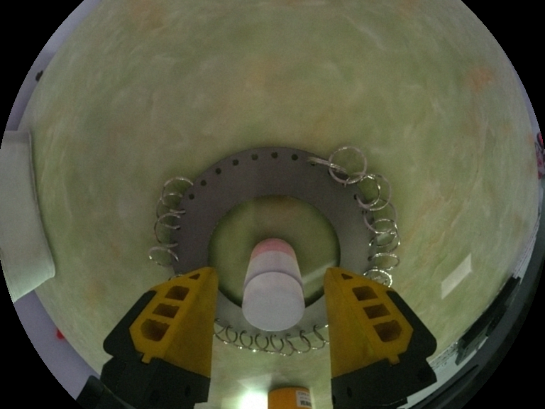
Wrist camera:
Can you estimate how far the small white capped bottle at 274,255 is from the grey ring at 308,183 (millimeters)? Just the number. 45
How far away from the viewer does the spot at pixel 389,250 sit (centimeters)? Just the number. 11.9
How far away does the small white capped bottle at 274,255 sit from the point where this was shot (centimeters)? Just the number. 9.1
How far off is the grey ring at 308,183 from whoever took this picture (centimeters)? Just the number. 10.8
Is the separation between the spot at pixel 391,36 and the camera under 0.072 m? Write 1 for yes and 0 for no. 0
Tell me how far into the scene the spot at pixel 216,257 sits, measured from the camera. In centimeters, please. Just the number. 12.0
